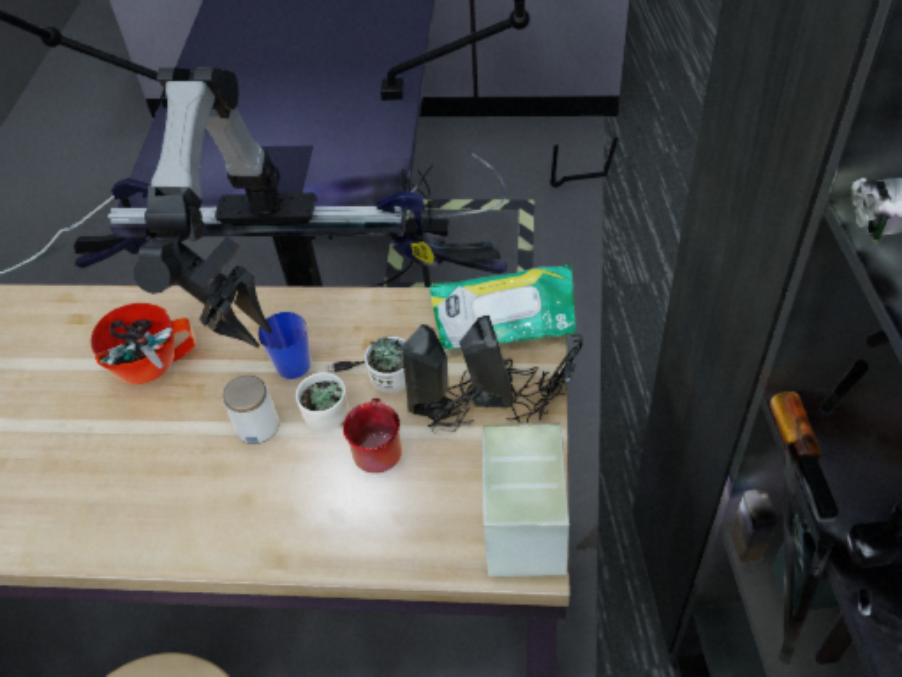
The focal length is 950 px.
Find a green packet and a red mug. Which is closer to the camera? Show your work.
Green packet: pixel (547, 300), depth ≈ 165.5 cm
Red mug: pixel (379, 448), depth ≈ 144.8 cm
Compare the depths: 144.8 < 165.5
Closer: red mug
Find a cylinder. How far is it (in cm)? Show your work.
Location: (249, 409)
Opposite edges: (238, 377), (264, 442)
Apparent span = √((264 − 238)² + (442 − 377)²) = 70 px
Physical span ≈ 11.7 cm
Depth = focal length × physical span / apparent span = 950 × 11.7 / 70 = 158.8 cm
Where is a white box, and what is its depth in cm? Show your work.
Location: (525, 468)
Opposite edges: (524, 423), (526, 576)
Apparent span = √((526 − 524)² + (576 − 423)²) = 153 px
Physical span ≈ 22.0 cm
Depth = focal length × physical span / apparent span = 950 × 22.0 / 153 = 136.6 cm
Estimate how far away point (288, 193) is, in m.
2.006
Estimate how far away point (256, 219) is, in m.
1.920
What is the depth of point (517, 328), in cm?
164.1
